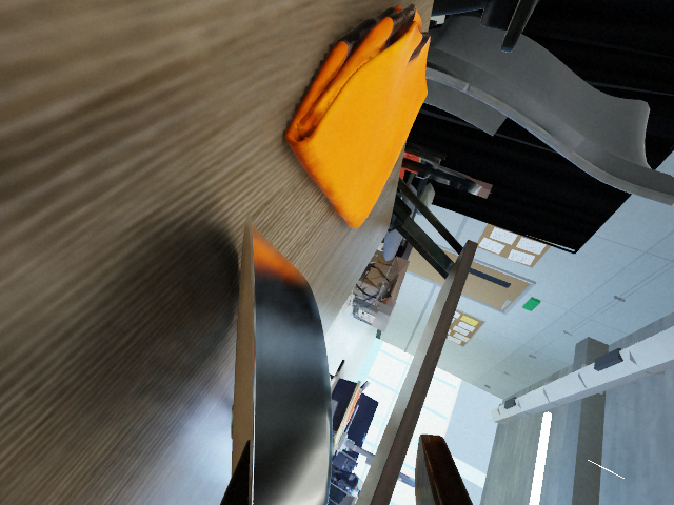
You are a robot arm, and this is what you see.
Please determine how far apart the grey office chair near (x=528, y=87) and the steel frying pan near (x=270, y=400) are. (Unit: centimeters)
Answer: 96.1
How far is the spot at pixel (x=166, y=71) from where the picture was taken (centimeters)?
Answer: 9.7
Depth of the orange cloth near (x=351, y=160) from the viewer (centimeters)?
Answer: 21.7
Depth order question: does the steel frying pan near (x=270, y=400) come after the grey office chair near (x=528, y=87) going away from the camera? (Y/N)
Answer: N
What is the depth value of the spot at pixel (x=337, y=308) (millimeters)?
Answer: 412
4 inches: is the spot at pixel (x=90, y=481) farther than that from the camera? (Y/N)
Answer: Y
